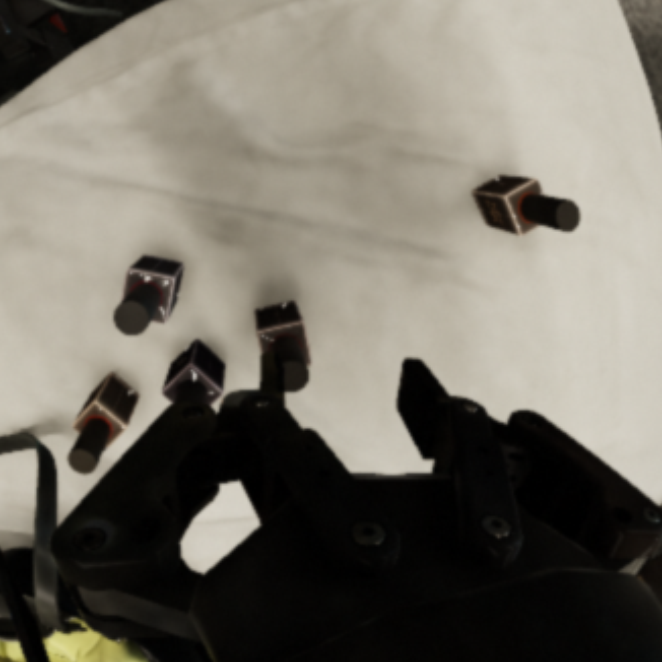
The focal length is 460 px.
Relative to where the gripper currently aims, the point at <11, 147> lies 179 mm to the left and 104 mm up.
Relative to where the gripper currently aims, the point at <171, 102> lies 80 mm to the left and 118 mm up.
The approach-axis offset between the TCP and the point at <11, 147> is 110 mm.
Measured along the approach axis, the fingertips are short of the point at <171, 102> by 118 mm.
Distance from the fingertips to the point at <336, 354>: 132 mm.
